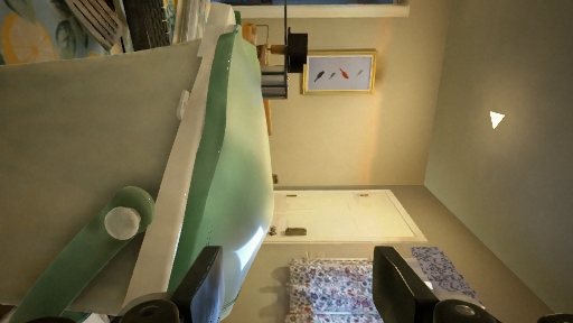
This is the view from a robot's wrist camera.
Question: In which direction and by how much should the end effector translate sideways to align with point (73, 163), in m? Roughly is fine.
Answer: left by 0.11

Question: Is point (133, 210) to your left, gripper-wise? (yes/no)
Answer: yes

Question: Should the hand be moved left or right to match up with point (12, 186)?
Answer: left

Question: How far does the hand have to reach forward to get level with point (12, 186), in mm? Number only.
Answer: 44

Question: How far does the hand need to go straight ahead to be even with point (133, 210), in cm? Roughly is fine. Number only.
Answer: 2

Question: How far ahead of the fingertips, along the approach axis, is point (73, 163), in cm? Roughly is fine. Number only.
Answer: 4

